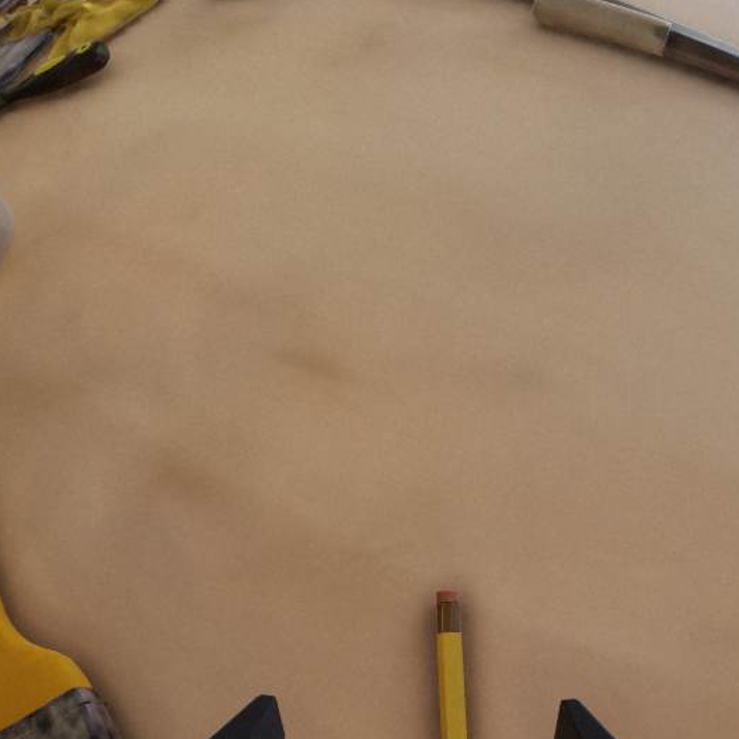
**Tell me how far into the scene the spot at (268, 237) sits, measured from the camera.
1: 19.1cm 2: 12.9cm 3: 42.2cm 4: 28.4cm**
4

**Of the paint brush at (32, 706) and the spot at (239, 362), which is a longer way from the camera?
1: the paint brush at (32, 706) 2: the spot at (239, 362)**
2

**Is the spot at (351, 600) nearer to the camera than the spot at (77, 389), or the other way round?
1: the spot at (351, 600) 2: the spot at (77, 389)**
1

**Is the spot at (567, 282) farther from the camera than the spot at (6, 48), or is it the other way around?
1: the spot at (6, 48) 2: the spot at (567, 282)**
1

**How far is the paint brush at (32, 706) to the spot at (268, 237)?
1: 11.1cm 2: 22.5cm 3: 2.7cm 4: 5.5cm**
2

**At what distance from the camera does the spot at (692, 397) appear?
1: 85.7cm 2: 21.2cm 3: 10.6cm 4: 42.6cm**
2

